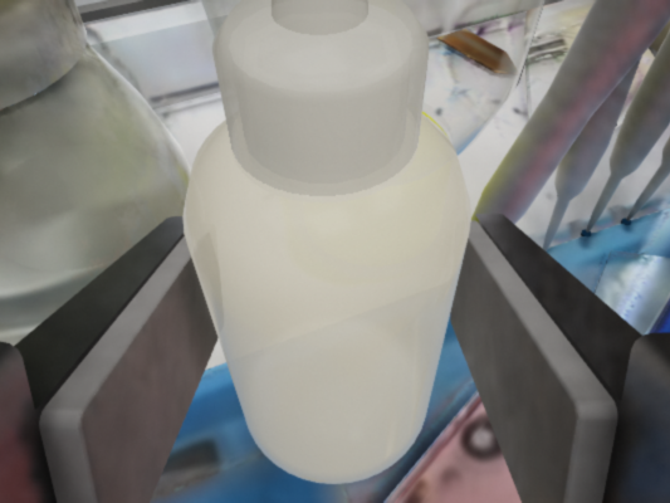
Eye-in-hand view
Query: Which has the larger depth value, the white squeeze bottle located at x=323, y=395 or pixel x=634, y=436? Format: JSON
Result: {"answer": "white squeeze bottle located at x=323, y=395"}
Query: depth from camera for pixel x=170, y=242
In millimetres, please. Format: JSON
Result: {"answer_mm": 77}
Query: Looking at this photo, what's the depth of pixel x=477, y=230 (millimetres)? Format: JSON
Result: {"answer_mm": 81}
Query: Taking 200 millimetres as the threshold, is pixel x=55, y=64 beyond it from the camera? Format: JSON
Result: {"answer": false}
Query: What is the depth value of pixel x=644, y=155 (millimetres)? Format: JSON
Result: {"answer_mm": 132}
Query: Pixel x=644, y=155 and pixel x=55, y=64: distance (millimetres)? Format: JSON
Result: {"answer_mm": 129}
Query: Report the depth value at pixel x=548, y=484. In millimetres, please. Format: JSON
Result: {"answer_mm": 48}
